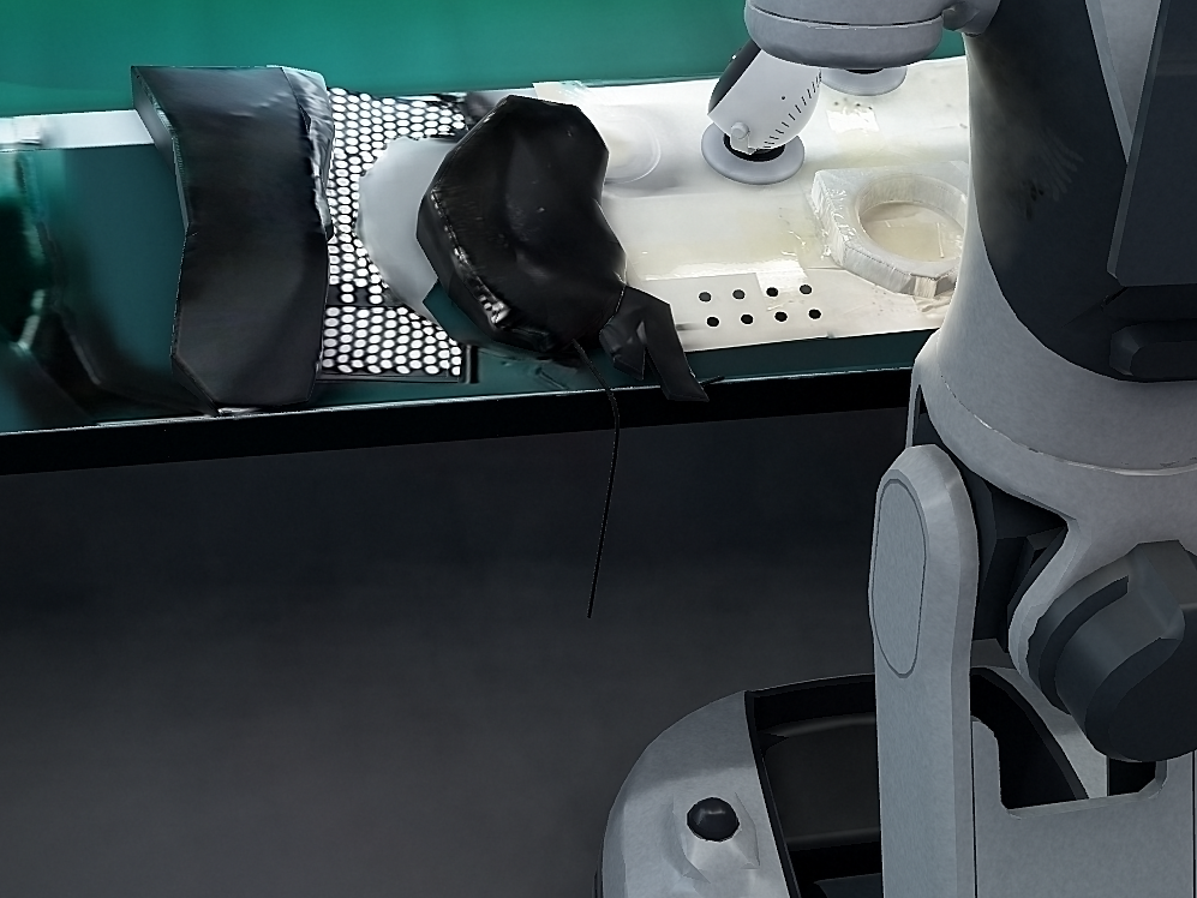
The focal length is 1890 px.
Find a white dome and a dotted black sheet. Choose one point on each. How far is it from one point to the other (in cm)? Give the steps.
White dome: pixel (756, 147), depth ≈ 170.7 cm
Dotted black sheet: pixel (406, 345), depth ≈ 156.5 cm
Difference in the image plane ≈ 35.7 cm
Depth difference = 170.7 - 156.5 = 14.2 cm
Total distance = √(difference in the image plane² + depth difference²) = √(35.7² + 14.2²) = 38.4 cm
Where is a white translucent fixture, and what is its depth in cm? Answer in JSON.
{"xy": [867, 184], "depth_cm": 170.2}
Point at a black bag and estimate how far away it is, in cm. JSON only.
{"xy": [548, 226], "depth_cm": 160.1}
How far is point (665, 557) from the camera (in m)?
2.407
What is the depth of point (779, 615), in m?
2.357
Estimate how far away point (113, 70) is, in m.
1.789
